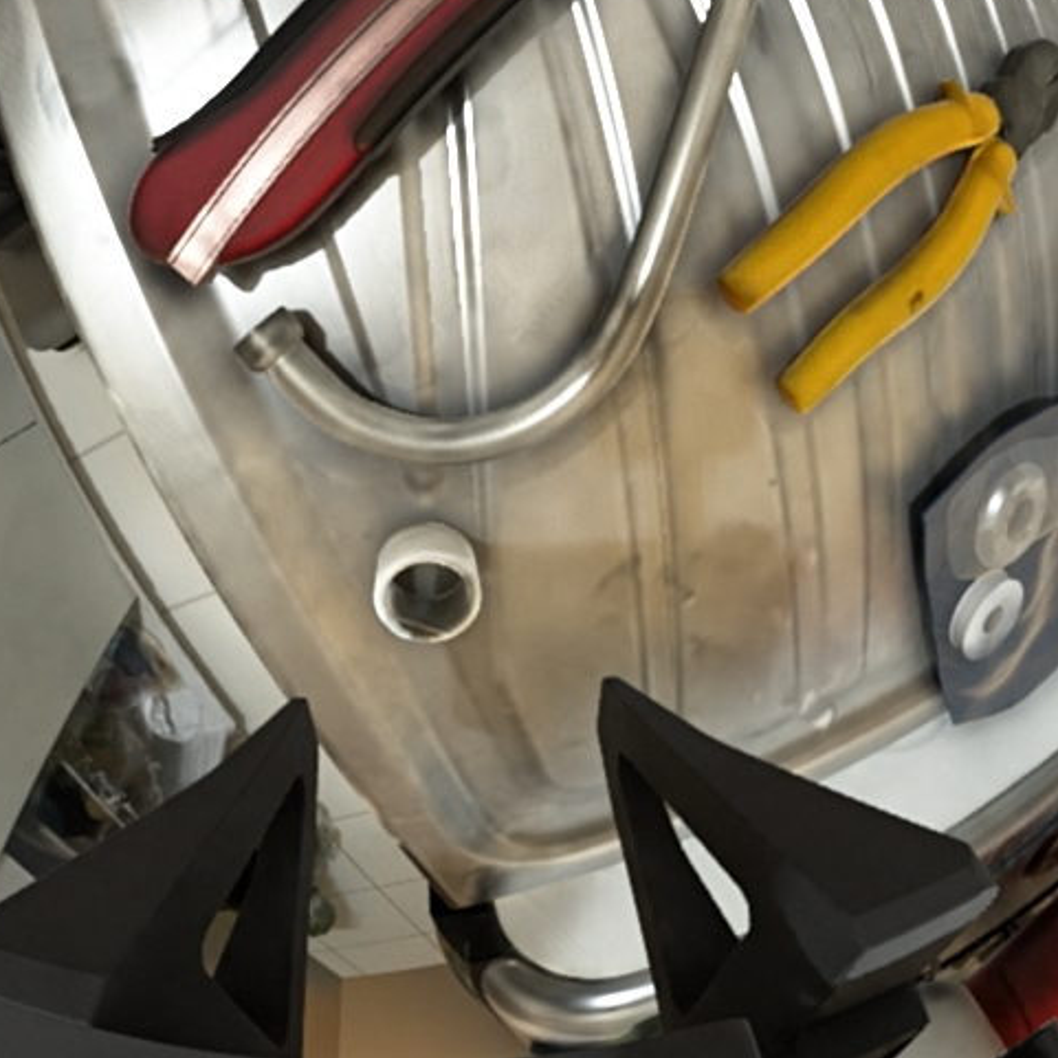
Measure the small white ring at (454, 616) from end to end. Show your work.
Physical size ≈ 3.5 cm
Opposite edges: (426, 521), (426, 642)
Size in pixels = 642 − 521 = 121 px
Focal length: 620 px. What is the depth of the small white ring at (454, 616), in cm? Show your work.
Distance = focal length × physical size ÷ size in pixels = 620 × 3.5 ÷ 121 = 17.9 cm
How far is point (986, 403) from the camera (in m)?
0.177
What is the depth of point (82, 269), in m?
0.135
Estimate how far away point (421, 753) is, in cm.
21.7
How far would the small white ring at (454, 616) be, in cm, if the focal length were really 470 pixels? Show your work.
Distance = focal length × physical size ÷ size in pixels = 470 × 3.5 ÷ 121 = 13.6 cm
